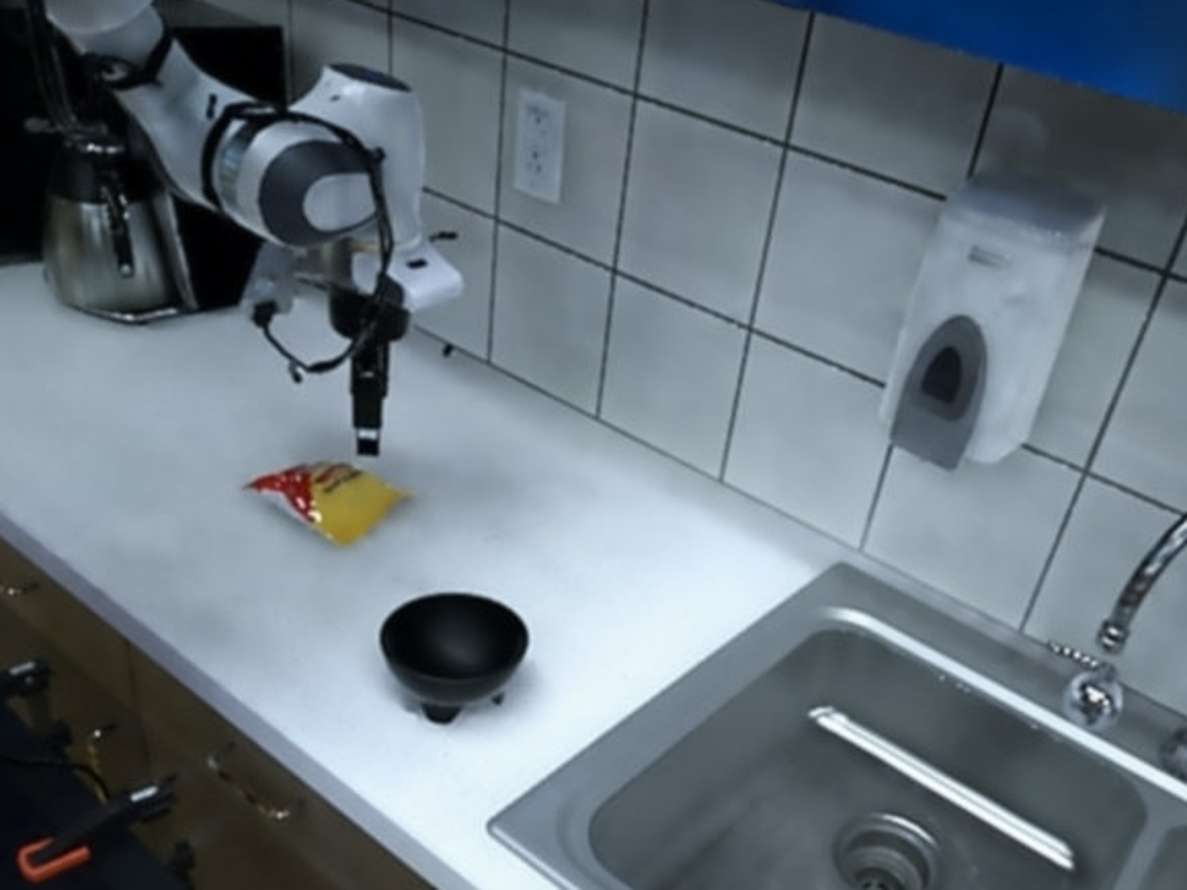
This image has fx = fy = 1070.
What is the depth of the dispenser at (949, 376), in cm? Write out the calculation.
True size ≈ 13.9 cm
Edges: (920, 457), (971, 318)
Apparent size = √((971 - 920)² + (457 - 318)²) = 148 px
Depth = focal length · true size / apparent size = 1070 · 13.9 / 148 = 100.5 cm
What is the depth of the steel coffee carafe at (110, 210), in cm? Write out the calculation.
True size ≈ 19.3 cm
Edges: (110, 153), (110, 309)
Apparent size = 309 - 153 = 156 px
Depth = focal length · true size / apparent size = 1070 · 19.3 / 156 = 132.4 cm
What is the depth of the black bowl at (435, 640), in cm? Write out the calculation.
True size ≈ 12.0 cm
Edges: (391, 676), (526, 625)
Apparent size = √((526 - 391)² + (676 - 625)²) = 144 px
Depth = focal length · true size / apparent size = 1070 · 12.0 / 144 = 89.2 cm
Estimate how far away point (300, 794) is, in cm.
95.0
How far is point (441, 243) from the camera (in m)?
1.445
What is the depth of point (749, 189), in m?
1.142
